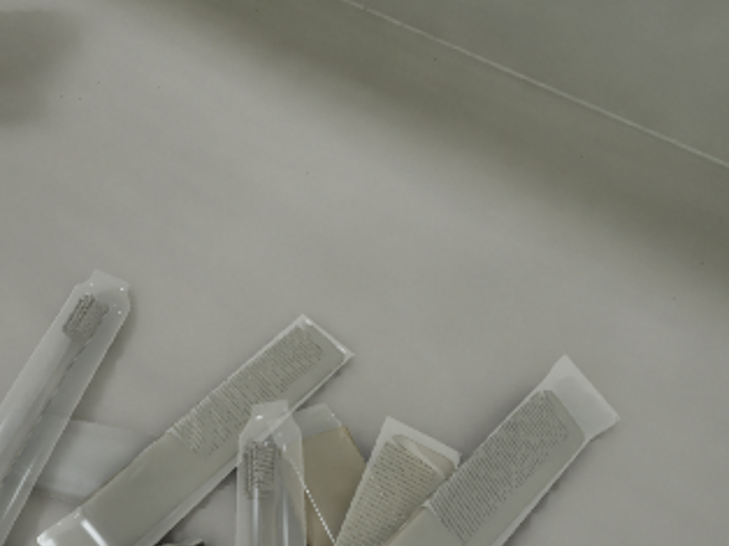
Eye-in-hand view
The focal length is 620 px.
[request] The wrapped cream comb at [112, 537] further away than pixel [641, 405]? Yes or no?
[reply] No.
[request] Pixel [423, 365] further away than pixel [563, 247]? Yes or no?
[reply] No.
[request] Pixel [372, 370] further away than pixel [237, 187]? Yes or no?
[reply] No.
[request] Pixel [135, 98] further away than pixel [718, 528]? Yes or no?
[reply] Yes.
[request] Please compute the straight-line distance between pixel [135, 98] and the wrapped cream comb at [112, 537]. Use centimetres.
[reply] 29.3 centimetres.
